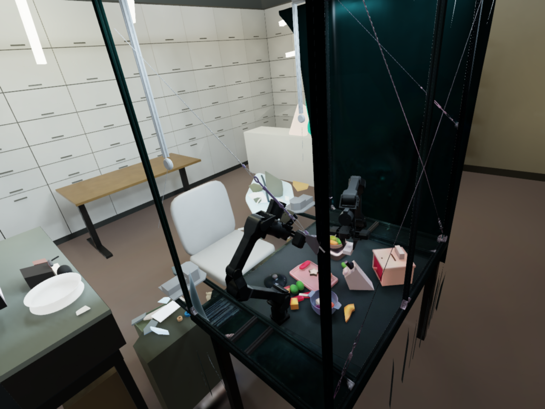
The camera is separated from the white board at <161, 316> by 1.64 m.
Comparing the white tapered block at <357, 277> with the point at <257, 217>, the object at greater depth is the white tapered block at <357, 277>.
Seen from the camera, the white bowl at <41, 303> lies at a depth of 1.26 m.
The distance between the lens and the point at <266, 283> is 1.48 m.
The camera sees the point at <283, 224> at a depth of 1.08 m.
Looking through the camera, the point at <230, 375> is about 1.45 m away.
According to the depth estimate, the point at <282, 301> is 1.20 m from the camera.
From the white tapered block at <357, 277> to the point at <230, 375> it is 0.80 m.
